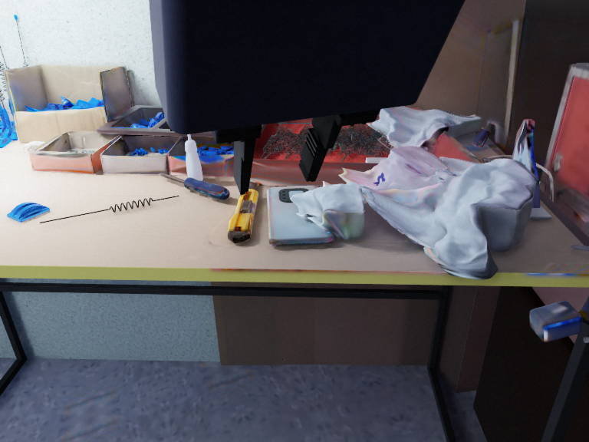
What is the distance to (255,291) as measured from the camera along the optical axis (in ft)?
4.072

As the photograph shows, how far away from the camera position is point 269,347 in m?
1.359

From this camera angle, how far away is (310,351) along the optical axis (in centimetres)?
136.5

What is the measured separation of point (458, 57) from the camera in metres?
0.977

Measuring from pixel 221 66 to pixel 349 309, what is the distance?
44.83 inches

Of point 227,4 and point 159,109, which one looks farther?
point 159,109

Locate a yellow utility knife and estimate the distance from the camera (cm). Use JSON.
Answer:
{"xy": [241, 218], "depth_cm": 62.0}

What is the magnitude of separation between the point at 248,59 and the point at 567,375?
0.600m

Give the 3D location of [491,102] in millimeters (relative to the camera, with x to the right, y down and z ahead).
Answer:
(408, -246, 982)

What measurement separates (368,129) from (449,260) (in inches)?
18.90

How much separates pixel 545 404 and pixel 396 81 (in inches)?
33.10

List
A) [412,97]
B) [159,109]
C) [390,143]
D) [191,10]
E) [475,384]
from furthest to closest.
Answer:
1. [475,384]
2. [159,109]
3. [390,143]
4. [412,97]
5. [191,10]

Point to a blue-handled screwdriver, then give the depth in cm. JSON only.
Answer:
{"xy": [218, 190], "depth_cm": 68.1}

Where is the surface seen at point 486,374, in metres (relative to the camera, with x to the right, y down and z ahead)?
(0.465, 0.370, 1.145)

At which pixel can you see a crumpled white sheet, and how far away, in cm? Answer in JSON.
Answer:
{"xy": [338, 201], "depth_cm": 57.5}

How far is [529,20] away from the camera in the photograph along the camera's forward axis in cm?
87.6

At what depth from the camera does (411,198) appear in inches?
23.76

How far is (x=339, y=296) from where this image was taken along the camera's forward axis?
1.235 metres

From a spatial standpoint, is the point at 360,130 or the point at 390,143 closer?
the point at 390,143

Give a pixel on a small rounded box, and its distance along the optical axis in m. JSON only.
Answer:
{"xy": [561, 313], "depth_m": 0.491}

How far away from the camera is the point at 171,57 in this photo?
20.2 cm
